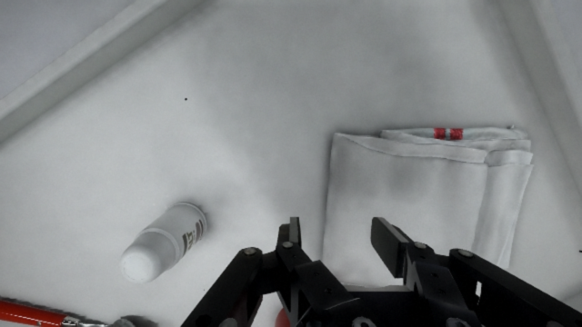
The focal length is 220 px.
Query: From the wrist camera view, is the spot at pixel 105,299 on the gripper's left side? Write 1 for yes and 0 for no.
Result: 1
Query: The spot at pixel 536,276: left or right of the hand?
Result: right
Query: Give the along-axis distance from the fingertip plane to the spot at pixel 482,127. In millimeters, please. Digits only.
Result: 46
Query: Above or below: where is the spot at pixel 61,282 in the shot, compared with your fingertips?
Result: below
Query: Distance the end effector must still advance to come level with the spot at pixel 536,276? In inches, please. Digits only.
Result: 2
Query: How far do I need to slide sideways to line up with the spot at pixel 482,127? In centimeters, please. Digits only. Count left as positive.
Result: -14
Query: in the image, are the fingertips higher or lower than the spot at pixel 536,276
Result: higher
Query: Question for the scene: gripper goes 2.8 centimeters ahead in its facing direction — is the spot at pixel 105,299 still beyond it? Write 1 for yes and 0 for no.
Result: 1
